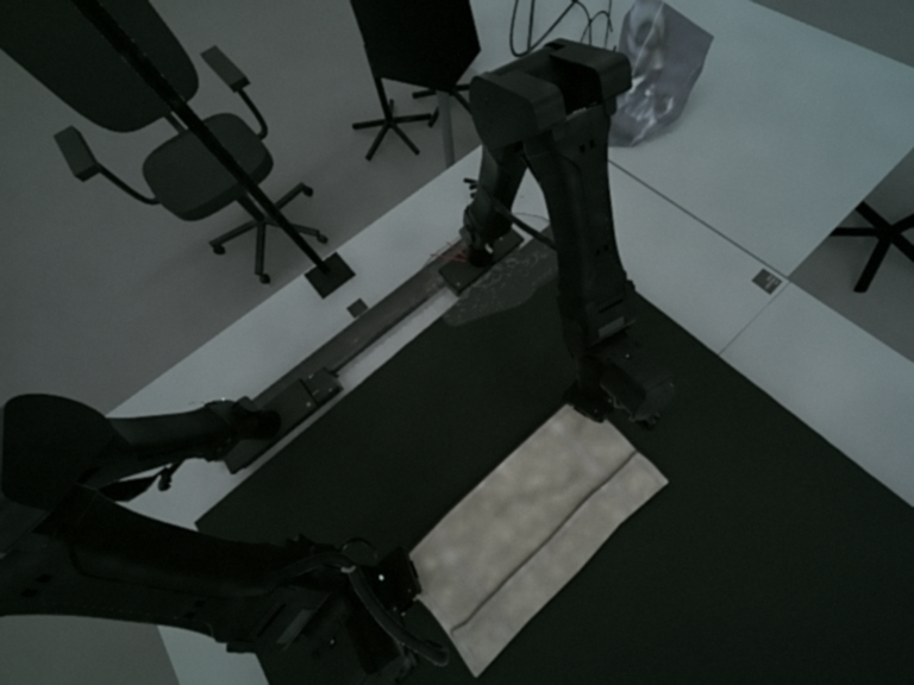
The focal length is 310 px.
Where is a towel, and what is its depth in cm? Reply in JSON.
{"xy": [603, 477], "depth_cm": 55.3}
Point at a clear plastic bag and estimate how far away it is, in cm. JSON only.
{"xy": [475, 303], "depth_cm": 67.1}
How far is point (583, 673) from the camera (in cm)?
47.5
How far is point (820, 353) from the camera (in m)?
0.612
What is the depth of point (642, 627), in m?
0.488
